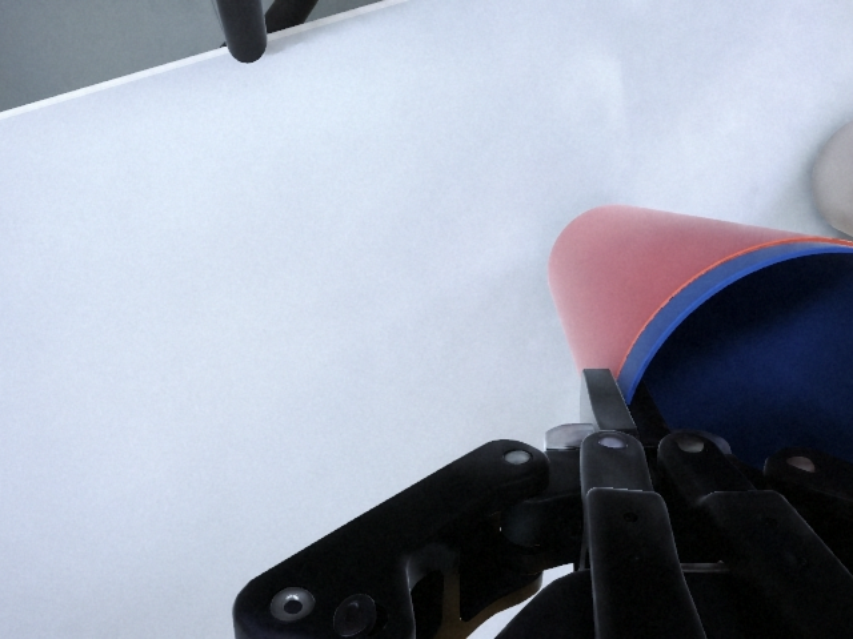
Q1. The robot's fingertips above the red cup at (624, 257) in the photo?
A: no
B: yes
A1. A: no

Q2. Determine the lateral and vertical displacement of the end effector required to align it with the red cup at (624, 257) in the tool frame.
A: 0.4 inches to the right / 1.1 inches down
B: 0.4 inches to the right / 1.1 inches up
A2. B: 0.4 inches to the right / 1.1 inches up

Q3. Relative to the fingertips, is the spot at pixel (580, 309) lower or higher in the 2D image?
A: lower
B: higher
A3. B: higher

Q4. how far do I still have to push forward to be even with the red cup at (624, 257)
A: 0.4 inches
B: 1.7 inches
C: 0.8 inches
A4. B: 1.7 inches

